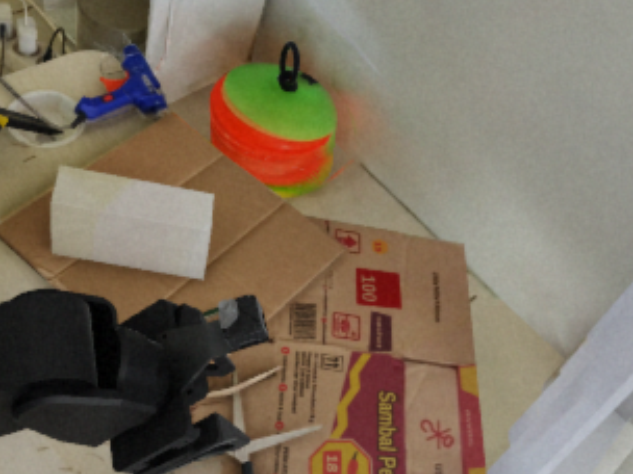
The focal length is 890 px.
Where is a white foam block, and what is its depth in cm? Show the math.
Position in the image: (103, 231)
Endpoints: (50, 208), (210, 235)
Apparent size = √((210 - 50)² + (235 - 208)²) = 162 px
Actual size ≈ 15.0 cm
Distance = focal length · actual size / apparent size = 890 · 15.0 / 162 = 82.4 cm
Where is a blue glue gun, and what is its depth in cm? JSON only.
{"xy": [140, 94], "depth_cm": 101.9}
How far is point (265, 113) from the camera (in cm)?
123.2
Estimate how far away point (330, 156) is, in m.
1.330
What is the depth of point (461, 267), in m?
1.018
